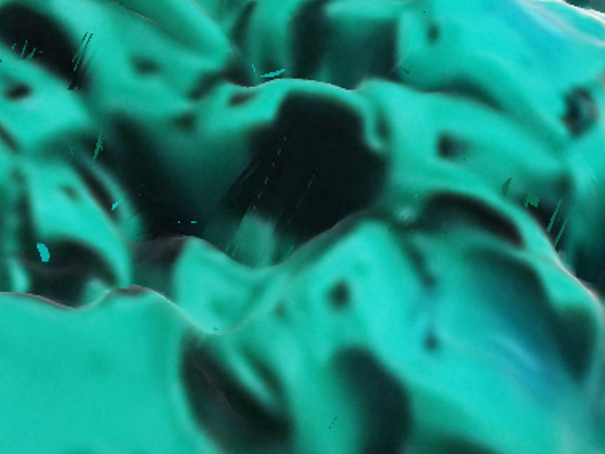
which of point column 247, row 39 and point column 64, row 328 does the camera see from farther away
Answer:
point column 247, row 39
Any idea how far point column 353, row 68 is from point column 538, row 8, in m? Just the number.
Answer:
0.053
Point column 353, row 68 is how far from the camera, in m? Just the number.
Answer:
0.309
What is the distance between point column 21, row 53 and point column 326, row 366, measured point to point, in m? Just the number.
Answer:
0.114
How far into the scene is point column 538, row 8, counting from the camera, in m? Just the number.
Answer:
0.302
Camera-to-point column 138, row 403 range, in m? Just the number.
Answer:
0.219
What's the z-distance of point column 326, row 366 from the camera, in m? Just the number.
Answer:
0.242
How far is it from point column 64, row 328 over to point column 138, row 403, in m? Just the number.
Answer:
0.024
